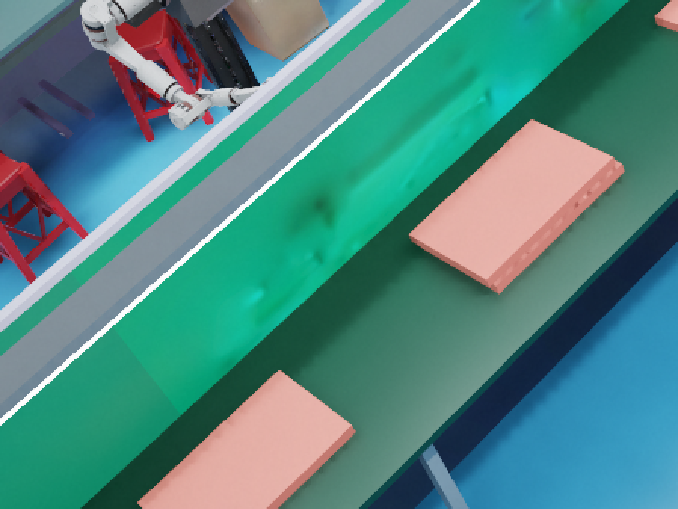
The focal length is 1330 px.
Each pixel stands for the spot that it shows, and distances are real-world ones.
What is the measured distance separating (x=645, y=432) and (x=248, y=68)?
1.889m

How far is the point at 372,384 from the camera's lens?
3.519 meters

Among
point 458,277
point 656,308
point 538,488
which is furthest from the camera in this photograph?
point 656,308

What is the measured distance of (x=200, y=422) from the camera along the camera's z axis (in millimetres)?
3652

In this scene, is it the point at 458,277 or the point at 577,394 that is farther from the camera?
the point at 577,394

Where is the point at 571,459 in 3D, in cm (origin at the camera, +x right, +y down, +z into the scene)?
(71.5, 63.1, 407.1)

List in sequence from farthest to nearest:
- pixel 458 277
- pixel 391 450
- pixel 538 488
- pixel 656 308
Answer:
pixel 656 308 > pixel 538 488 > pixel 458 277 > pixel 391 450

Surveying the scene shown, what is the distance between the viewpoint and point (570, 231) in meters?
3.624

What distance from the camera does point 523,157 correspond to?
12.432ft

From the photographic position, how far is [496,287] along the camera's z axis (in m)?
3.553

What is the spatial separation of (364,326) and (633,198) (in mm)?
814

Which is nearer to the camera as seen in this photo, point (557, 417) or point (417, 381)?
point (417, 381)

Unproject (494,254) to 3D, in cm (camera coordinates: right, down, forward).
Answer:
(41.9, 0.0, 358.1)

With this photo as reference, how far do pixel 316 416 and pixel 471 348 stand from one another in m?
0.443

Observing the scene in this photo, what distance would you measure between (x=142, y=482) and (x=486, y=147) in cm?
139.8

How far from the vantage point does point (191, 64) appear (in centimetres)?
588.9

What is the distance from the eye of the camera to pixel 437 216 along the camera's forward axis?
375.7 centimetres

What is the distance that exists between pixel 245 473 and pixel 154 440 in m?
0.358

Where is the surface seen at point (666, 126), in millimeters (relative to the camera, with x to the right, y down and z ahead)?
(928, -364, 3758)

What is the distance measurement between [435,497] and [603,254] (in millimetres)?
1068

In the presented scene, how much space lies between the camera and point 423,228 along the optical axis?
3744 mm

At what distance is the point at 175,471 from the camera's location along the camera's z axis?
3522 mm

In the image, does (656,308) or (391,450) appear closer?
(391,450)
